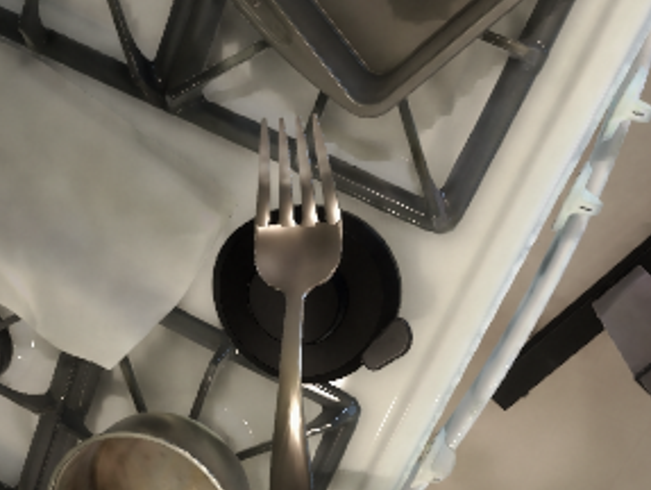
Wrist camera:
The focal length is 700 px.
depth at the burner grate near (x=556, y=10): 45.4 cm.
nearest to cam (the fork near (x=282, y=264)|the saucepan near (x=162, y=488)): The fork.
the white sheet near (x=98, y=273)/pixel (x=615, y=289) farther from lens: Pixel (x=615, y=289).
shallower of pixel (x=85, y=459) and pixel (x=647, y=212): Pixel (x=85, y=459).
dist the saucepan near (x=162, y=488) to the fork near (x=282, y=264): 42.3 cm.
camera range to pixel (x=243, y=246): 49.0 cm.
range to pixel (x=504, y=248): 49.2 cm.
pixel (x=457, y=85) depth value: 50.8 cm.
